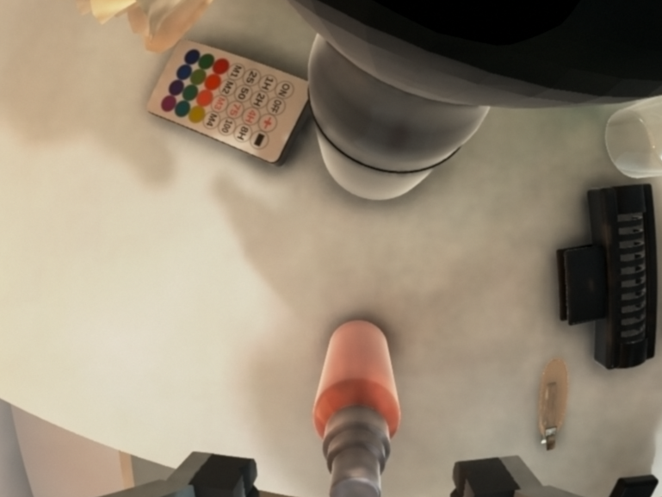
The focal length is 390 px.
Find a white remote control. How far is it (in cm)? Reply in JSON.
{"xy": [231, 102], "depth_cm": 16.8}
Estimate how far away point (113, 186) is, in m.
0.19
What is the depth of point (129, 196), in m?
0.19
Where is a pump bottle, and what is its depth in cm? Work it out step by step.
Pixel: (364, 375)
Edges: (320, 380), (394, 380)
Size in the image = 394 - 320 = 74 px
True size ≈ 2.6 cm
Distance = focal length * true size / size in the image = 390 * 2.6 / 74 = 13.7 cm
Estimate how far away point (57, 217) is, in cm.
19.6
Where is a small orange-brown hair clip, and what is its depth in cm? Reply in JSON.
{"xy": [555, 373], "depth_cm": 19.0}
